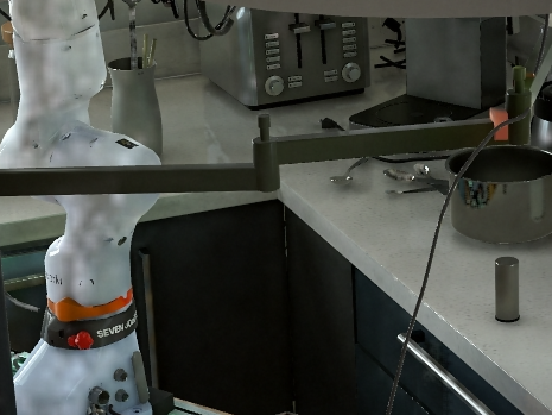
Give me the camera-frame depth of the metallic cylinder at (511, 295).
The range from the camera to the metallic cylinder at (511, 295) is 2.52m.
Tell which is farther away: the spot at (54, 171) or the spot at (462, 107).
Of the spot at (54, 171) and the spot at (462, 107), the one sitting further away is the spot at (462, 107).
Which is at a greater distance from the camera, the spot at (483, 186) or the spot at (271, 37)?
For the spot at (483, 186) versus the spot at (271, 37), the deeper object is the spot at (271, 37).
